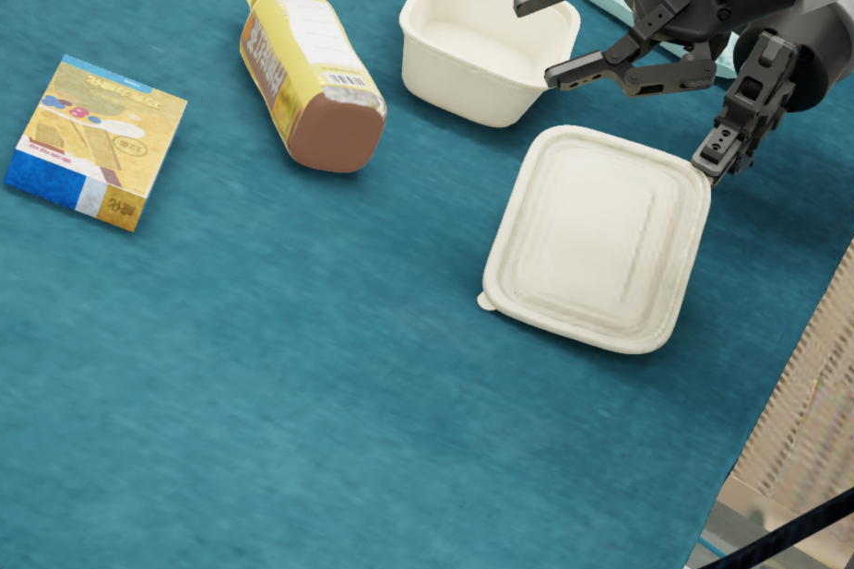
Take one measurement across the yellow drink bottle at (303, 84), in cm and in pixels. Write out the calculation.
Physical span ≈ 7.1 cm
Endpoints: (266, 103), (358, 57)
Apparent span = √((358 − 266)² + (103 − 57)²) = 103 px
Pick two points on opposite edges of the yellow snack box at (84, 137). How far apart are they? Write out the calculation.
Physical span ≈ 8.8 cm
Endpoints: (31, 117), (161, 167)
Apparent span = √((161 − 31)² + (167 − 117)²) = 139 px
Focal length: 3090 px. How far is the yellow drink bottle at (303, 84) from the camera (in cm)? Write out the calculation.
Depth = focal length × physical span ÷ apparent span = 3090 × 7.1 ÷ 103 = 213.0 cm
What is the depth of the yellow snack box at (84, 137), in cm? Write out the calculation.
Depth = focal length × physical span ÷ apparent span = 3090 × 8.8 ÷ 139 = 195.6 cm
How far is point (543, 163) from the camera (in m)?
2.121
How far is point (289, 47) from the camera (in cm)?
212.9
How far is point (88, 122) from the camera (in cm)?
199.3
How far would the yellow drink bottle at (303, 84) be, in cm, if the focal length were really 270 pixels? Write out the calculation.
Depth = focal length × physical span ÷ apparent span = 270 × 7.1 ÷ 103 = 18.6 cm
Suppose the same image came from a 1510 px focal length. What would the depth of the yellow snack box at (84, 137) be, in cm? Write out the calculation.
Depth = focal length × physical span ÷ apparent span = 1510 × 8.8 ÷ 139 = 95.6 cm
